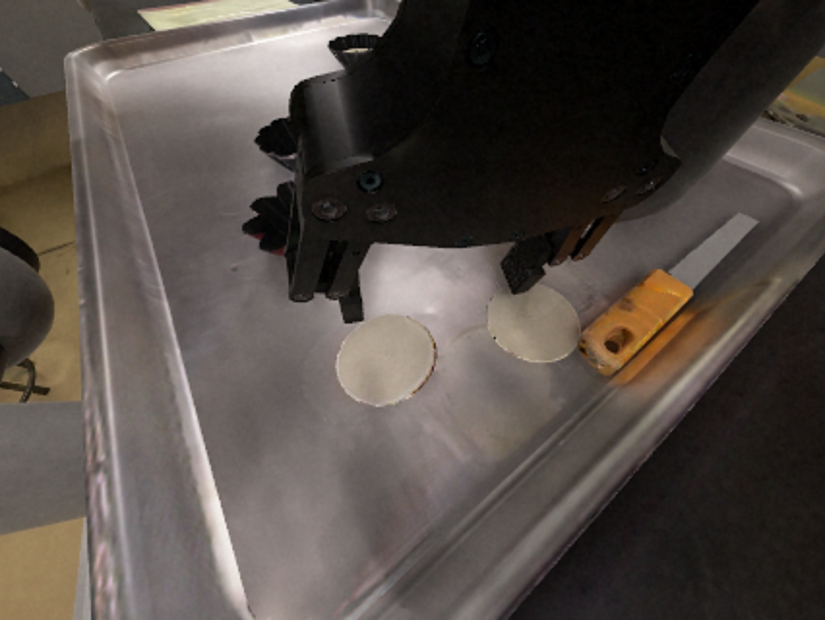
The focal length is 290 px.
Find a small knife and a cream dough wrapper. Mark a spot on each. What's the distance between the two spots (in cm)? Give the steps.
Small knife: pixel (632, 309), depth ~ 13.5 cm
Cream dough wrapper: pixel (518, 330), depth ~ 14.0 cm
Difference in the image plane ~ 5.3 cm
Depth difference = 14.0 - 13.5 = 0.5 cm
Total distance = sqrt(difference in the image plane**2 + depth difference**2) = sqrt(5.3**2 + 0.5**2) = 5.3 cm
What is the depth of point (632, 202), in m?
0.081
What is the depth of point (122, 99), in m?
0.301
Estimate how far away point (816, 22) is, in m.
0.101
